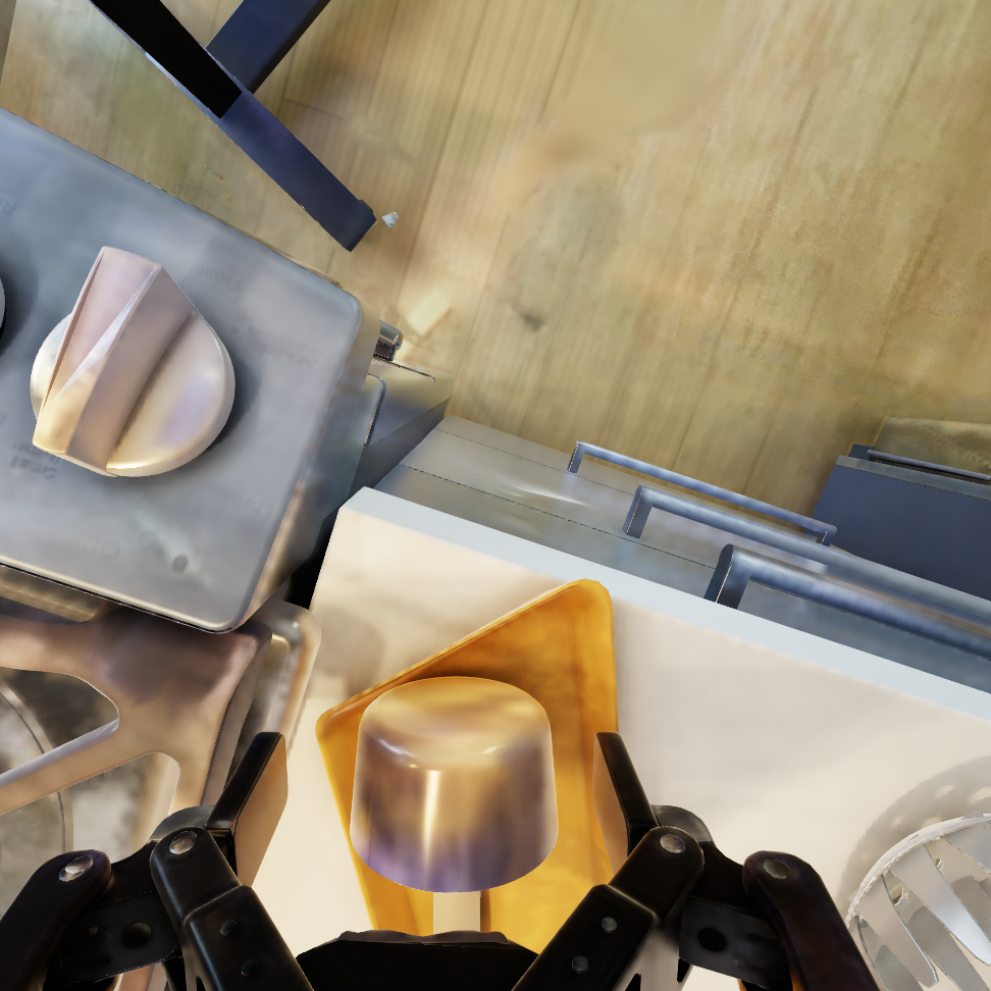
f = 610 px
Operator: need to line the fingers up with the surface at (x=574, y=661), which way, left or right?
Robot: right
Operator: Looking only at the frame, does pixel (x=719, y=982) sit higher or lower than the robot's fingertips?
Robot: lower
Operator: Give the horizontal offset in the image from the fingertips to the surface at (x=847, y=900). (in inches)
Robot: right: 5.6 in
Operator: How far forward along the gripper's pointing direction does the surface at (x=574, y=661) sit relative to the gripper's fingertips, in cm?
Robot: approx. 2.1 cm
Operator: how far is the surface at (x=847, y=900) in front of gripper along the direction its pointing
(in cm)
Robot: approx. 2.0 cm
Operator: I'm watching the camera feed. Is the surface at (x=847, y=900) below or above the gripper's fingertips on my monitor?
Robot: below
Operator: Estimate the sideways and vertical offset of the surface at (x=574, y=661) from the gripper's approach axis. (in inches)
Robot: right: 1.7 in, up: 0.5 in
